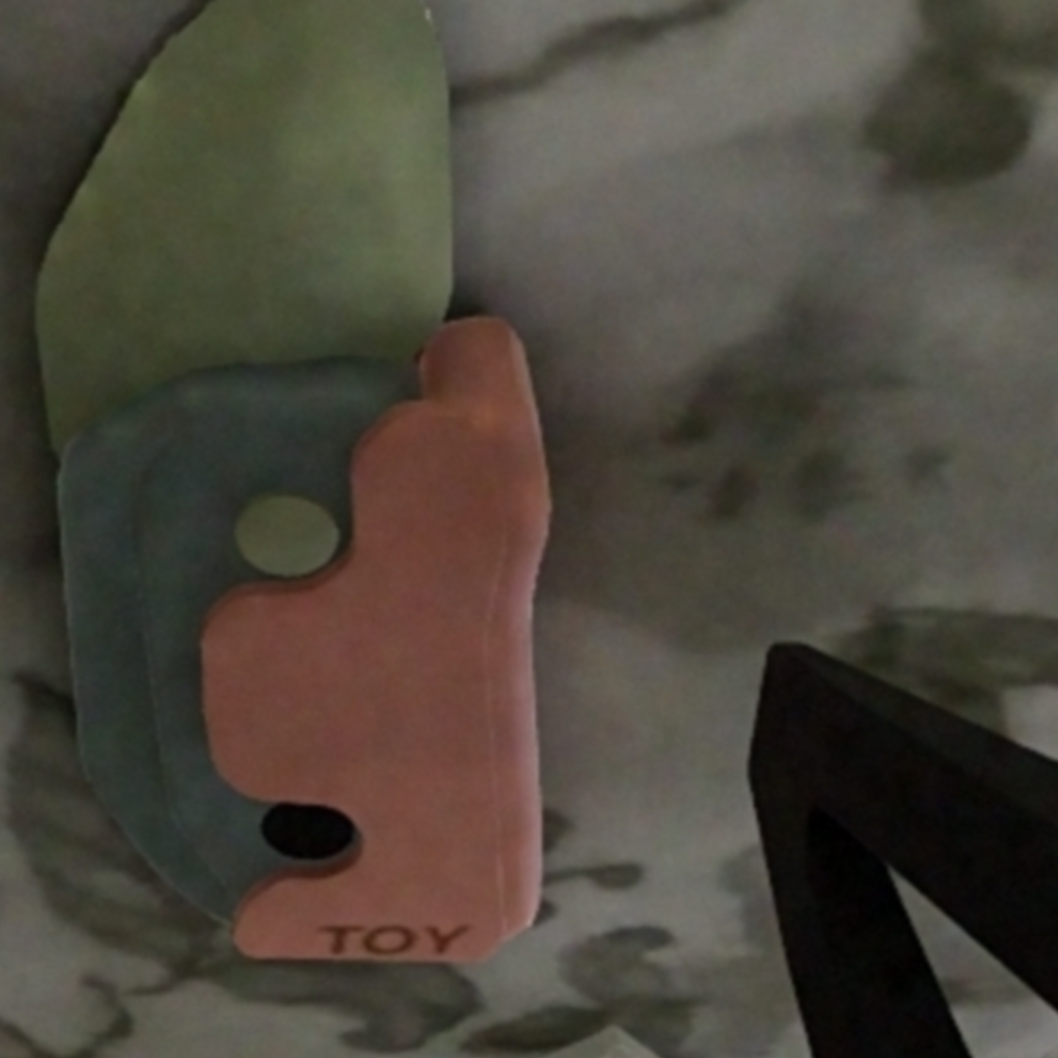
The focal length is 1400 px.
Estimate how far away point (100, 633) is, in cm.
13.0
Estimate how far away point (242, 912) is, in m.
0.148
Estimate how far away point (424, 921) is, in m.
0.148
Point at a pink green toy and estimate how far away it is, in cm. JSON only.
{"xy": [351, 456], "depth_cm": 11.4}
